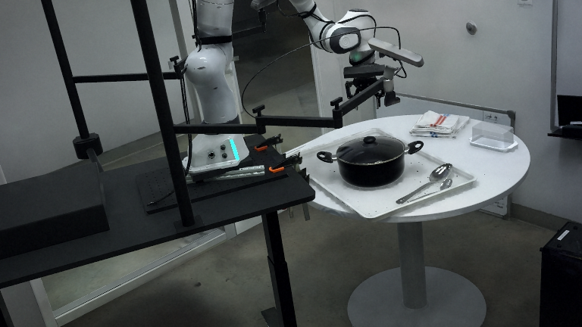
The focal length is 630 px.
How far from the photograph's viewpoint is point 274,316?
2.67 metres

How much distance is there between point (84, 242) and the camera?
180.7 centimetres

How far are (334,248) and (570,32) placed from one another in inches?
58.71

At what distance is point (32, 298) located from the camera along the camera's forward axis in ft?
9.28

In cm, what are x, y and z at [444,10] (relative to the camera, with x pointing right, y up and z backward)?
(76.6, 76.6, -313.4)

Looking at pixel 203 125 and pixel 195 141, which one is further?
pixel 195 141

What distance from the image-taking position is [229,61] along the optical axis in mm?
1996

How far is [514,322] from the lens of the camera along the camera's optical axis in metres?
2.53

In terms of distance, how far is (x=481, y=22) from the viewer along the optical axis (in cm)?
299.3

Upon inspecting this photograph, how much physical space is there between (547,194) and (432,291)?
2.642 ft

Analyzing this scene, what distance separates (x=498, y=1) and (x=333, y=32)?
4.107 feet

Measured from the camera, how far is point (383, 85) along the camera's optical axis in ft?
5.30

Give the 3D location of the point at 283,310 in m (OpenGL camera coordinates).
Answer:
(-0.030, -0.548, -2.334)

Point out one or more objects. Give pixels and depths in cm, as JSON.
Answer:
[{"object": "folded towel", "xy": [430, 124], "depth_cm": 253.3}, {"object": "white folded towels", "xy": [464, 121], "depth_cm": 260.4}, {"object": "clear butter dish cover", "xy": [497, 138], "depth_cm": 232.7}, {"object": "black pot", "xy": [389, 174], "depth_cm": 217.4}, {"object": "large steel spoon", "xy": [433, 177], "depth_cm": 220.7}, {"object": "glass lid", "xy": [360, 148], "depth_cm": 222.0}]

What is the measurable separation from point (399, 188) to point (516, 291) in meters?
0.92

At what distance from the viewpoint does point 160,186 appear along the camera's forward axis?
6.765ft

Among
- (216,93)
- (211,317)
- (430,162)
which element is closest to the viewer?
(216,93)

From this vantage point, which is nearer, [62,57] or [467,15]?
[62,57]
